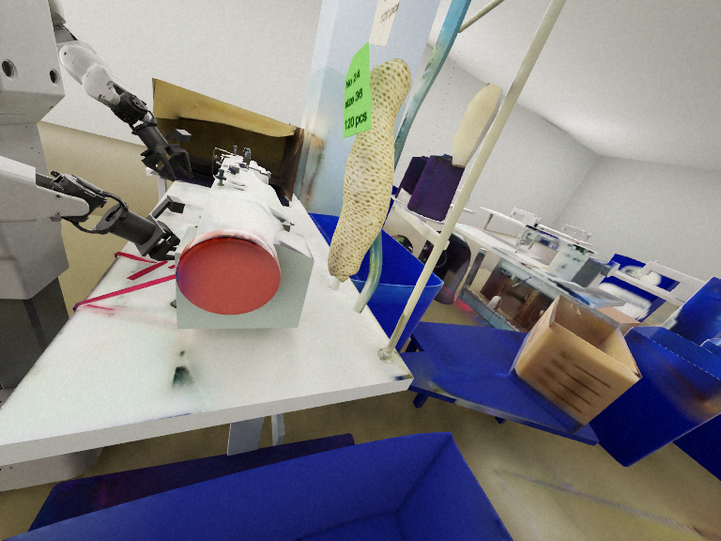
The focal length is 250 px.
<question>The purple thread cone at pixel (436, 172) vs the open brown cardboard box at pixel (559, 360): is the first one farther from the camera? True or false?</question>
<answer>false</answer>
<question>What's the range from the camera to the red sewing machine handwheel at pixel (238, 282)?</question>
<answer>Close to 36 cm.</answer>
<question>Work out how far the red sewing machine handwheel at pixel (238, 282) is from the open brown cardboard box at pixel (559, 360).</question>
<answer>Estimated: 135 cm.</answer>
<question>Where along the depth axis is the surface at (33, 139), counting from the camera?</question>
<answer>I'd say 57 cm.</answer>
